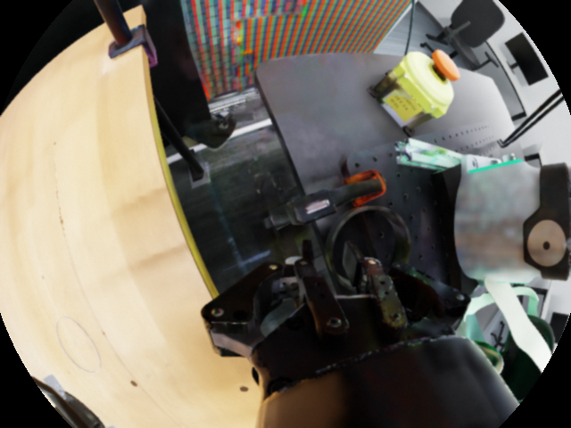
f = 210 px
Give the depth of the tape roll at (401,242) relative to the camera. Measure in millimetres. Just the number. 183
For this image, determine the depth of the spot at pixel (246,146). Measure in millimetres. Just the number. 1036
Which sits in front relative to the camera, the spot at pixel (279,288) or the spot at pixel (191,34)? spot at pixel (279,288)
